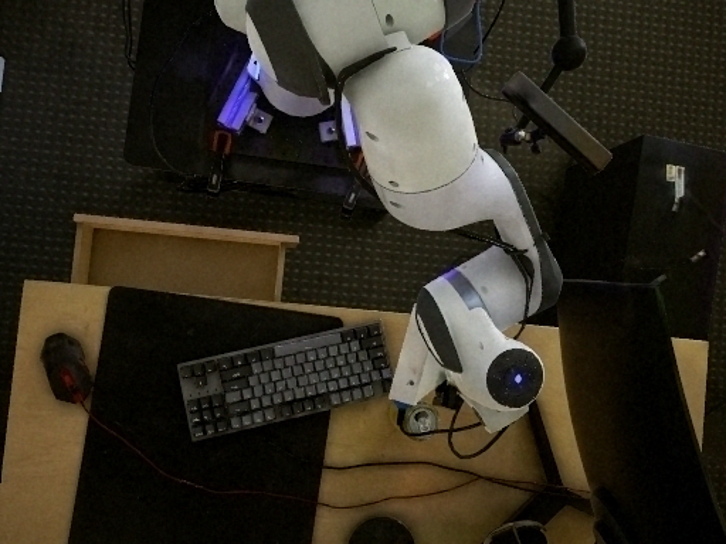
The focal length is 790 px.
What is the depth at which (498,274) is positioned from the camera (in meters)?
0.930

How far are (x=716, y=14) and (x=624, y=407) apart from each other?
1788 mm

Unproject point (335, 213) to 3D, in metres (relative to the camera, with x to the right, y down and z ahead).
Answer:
(-0.076, -0.161, 2.169)

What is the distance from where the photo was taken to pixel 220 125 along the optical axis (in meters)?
1.386

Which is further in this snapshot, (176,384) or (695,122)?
(695,122)

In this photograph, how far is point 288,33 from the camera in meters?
0.683

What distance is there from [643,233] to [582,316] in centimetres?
73.5

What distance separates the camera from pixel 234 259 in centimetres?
153.1

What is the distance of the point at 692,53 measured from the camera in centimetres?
232.6

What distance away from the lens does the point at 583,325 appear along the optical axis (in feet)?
3.706

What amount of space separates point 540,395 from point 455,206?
0.769 metres

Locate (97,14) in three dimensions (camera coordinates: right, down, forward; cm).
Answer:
(-70.7, -68.4, 210.8)

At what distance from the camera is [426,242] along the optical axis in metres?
2.199

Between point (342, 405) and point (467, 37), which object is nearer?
point (342, 405)

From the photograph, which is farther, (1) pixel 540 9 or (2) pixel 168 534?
(1) pixel 540 9

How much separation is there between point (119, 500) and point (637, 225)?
1222 millimetres

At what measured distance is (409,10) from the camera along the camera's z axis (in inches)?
27.46

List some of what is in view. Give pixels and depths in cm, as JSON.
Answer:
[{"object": "black desk mat", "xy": [152, 347], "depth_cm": 134.9}, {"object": "black monitor", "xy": [669, 505], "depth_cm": 94.2}]
